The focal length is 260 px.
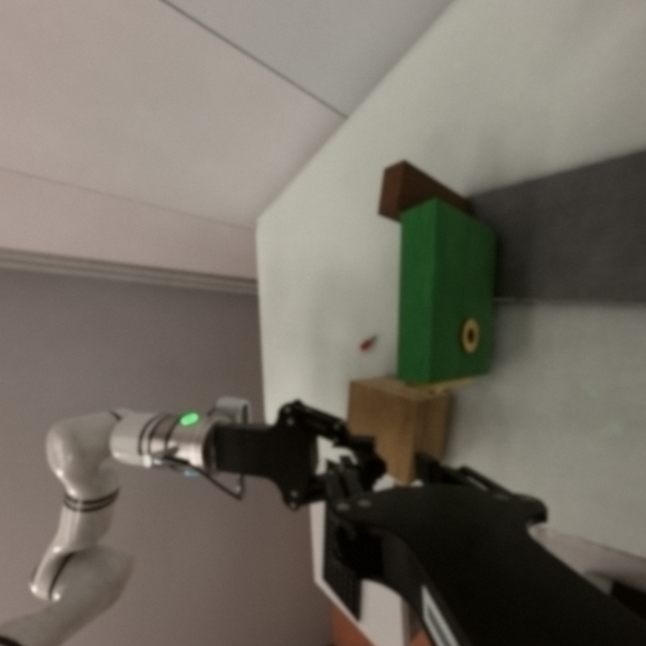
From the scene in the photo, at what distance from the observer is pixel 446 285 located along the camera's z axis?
0.774 feet

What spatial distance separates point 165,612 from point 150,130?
5.559 ft

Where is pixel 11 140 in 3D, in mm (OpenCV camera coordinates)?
(-523, -290, 418)

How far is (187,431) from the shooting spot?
0.712 feet

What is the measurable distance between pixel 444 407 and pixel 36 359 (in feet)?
4.078

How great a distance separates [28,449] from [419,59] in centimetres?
140.8

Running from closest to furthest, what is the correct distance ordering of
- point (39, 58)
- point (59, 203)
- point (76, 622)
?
point (76, 622) < point (39, 58) < point (59, 203)

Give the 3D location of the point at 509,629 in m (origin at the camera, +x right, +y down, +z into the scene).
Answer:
(0.043, 0.073, 0.055)

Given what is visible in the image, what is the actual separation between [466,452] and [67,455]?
0.450 m

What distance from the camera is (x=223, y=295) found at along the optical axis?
1262mm

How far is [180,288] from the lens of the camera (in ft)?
3.719

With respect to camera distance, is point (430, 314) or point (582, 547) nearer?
point (430, 314)

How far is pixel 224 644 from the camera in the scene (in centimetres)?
97.3

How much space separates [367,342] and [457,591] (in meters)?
0.357

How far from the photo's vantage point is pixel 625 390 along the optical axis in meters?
0.234

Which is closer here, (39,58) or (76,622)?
(76,622)

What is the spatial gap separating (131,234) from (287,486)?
2.796 ft

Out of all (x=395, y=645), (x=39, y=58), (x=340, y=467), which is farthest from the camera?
(x=395, y=645)

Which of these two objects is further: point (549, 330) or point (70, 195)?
point (70, 195)

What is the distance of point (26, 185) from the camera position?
508mm

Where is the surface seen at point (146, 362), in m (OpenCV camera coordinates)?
(-0.763, 0.192, 0.988)

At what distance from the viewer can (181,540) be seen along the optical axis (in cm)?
94.1

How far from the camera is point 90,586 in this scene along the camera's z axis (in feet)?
0.766
